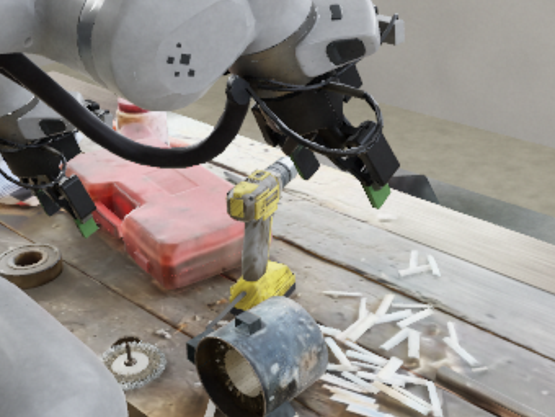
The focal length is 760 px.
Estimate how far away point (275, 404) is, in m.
0.97
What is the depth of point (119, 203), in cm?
145.1
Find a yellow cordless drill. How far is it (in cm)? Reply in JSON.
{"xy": [260, 278], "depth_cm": 121.4}
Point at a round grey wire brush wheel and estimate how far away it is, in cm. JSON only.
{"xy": [128, 363], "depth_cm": 110.7}
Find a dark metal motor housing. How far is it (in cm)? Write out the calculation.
Position in the image: (275, 336)
Opposite edges: (208, 398), (324, 338)
Size in the image = √((324 − 208)² + (398 − 338)²) = 131 px
True size ≈ 18.1 cm
Depth = focal length × true size / size in the image = 760 × 18.1 / 131 = 105.0 cm
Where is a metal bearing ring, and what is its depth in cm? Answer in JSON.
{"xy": [28, 264], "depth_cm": 137.7}
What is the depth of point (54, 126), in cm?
97.0
